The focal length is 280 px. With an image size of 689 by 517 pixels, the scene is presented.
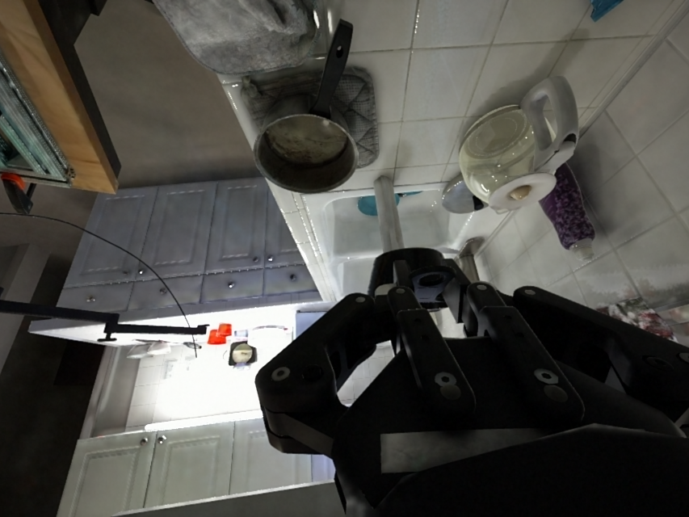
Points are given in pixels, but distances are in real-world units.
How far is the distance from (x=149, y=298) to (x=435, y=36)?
162.0cm

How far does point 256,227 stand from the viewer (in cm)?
159.3

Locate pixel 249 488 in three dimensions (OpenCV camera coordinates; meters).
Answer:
(-0.435, 1.074, 1.344)

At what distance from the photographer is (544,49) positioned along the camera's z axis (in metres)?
0.369

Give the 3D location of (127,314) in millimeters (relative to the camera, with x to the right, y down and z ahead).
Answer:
(-1012, 263, 1405)

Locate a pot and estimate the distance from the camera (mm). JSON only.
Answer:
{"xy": [300, 129], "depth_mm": 465}

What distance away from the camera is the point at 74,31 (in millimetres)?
513

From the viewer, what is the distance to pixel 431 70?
392 millimetres

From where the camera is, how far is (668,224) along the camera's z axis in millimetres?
367

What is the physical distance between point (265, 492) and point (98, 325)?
1.573 meters

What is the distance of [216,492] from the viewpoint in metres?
1.350

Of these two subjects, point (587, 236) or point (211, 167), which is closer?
point (587, 236)

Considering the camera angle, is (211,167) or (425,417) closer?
(425,417)

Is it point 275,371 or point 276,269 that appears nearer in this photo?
point 275,371

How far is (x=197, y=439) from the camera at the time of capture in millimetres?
1453

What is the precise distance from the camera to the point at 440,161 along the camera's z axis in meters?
0.558

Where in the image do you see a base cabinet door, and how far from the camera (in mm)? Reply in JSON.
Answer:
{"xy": [238, 199], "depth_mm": 1684}

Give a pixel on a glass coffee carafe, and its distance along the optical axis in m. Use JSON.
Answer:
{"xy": [508, 149], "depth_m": 0.404}

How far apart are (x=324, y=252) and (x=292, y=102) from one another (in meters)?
0.532

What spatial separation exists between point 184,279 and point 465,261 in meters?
1.354
